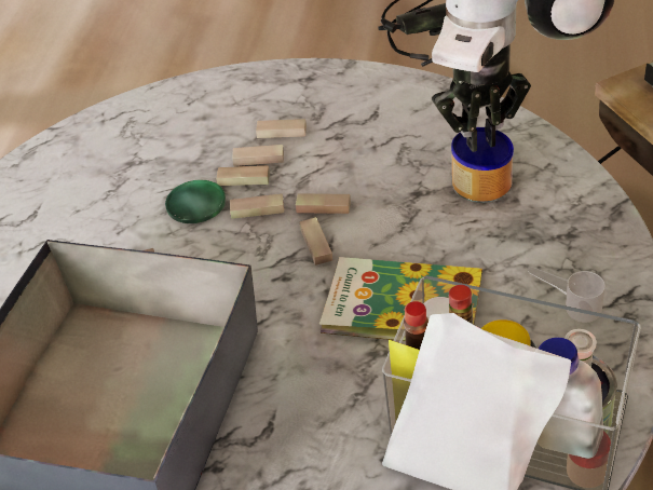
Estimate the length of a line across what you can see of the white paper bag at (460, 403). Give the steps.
Real size ≈ 14.4 cm
Opposite edges: (409, 386), (541, 431)
Apparent size = sqrt((541 - 409)^2 + (431 - 386)^2) = 139 px
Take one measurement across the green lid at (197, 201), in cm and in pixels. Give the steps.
Real size ≈ 8.8 cm
Opposite edges: (165, 201), (225, 201)
Apparent size = 225 - 165 = 60 px
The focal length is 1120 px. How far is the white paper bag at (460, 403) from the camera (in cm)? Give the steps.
Distance = focal length * real size / apparent size = 1120 * 14.4 / 139 = 116.0 cm
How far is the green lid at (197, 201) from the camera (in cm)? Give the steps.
Distance = focal length * real size / apparent size = 1120 * 8.8 / 60 = 164.3 cm
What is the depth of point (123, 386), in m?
1.358
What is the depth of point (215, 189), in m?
1.623
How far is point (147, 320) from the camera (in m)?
1.439
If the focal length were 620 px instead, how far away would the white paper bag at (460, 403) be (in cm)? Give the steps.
Distance = focal length * real size / apparent size = 620 * 14.4 / 139 = 64.2 cm
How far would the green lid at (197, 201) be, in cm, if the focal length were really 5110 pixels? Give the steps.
Distance = focal length * real size / apparent size = 5110 * 8.8 / 60 = 749.5 cm
